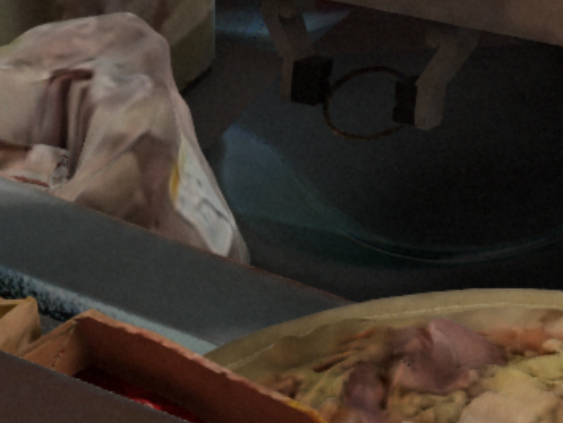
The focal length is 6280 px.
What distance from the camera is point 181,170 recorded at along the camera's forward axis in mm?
2717

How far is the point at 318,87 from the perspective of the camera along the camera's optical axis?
2.527 meters

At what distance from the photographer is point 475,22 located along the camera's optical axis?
97.44 inches

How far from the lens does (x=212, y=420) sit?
2.058 m

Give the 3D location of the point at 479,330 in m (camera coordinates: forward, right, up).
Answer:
(2.428, 0.077, -0.046)

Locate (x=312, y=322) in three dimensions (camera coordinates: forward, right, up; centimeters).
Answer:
(244.2, 1.2, -4.3)

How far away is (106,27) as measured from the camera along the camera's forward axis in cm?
274.0

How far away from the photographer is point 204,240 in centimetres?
272.8

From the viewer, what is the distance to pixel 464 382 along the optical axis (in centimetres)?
239.9

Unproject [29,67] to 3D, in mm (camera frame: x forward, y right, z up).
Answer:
(2740, -110, 63)

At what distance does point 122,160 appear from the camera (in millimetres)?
2679

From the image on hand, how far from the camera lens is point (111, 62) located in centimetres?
272.0
